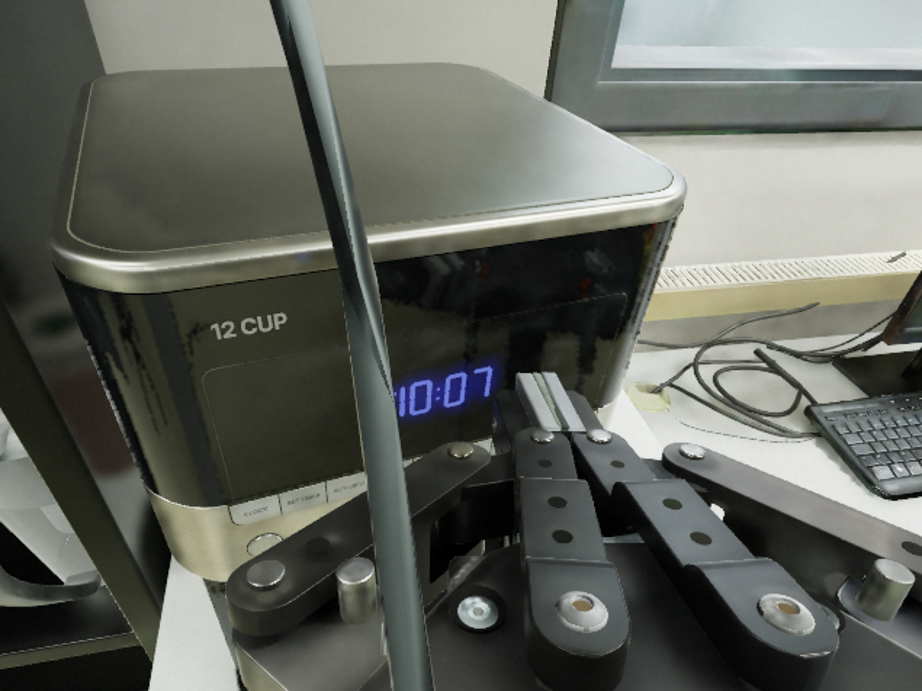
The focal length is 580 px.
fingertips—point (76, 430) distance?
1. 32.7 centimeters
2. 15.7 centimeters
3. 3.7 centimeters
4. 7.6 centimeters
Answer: 1.
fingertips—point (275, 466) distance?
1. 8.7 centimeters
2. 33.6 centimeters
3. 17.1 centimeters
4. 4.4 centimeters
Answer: 1.
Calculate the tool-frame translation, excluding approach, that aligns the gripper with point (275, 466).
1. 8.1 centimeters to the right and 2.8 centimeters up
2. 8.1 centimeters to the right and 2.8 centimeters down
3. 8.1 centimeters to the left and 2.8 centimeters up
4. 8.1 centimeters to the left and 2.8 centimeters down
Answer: 4.
